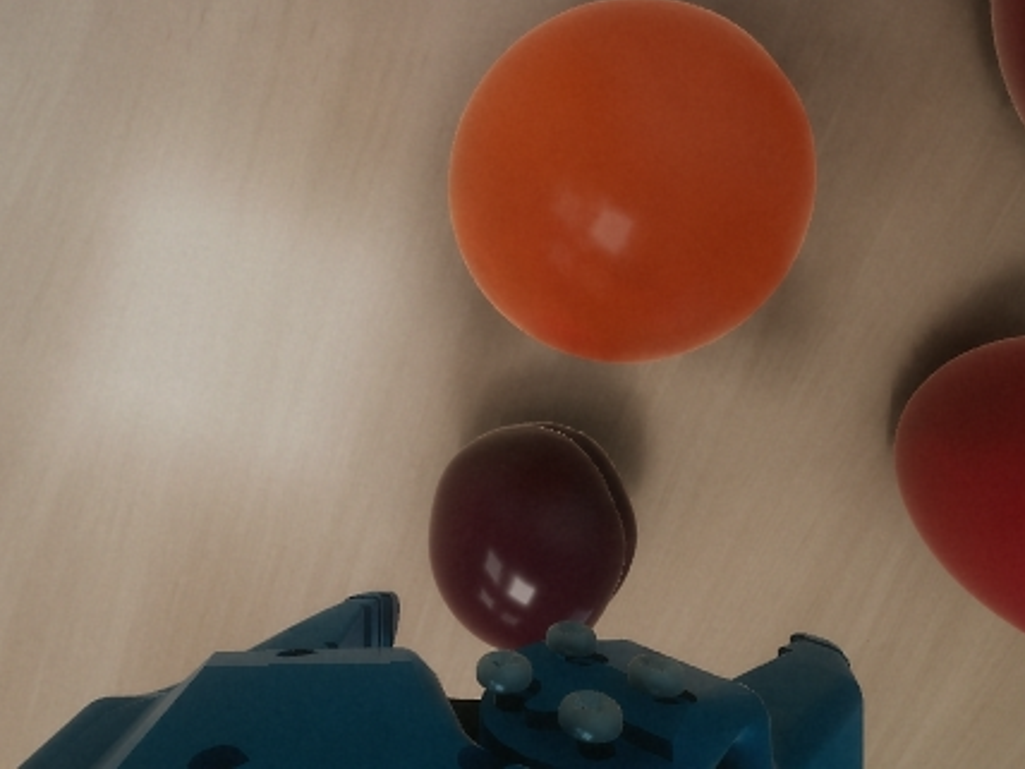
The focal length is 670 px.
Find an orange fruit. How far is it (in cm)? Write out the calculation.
Location: (571, 144)
Opposite edges: (500, 311), (763, 48)
Size in pixels = √((763 − 500)² + (311 − 48)²) = 372 px
Physical size ≈ 6.4 cm
Distance from the camera = focal length × physical size ÷ size in pixels = 670 × 6.4 ÷ 372 = 11.5 cm
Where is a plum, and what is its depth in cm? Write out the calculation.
Location: (492, 528)
Opposite edges: (428, 562), (629, 502)
Size in pixels = √((629 − 428)² + (562 − 502)²) = 210 px
Physical size ≈ 5.1 cm
Distance from the camera = focal length × physical size ÷ size in pixels = 670 × 5.1 ÷ 210 = 16.3 cm
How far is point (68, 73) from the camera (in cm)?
16.2
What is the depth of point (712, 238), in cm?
10.7
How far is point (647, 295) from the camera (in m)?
0.11
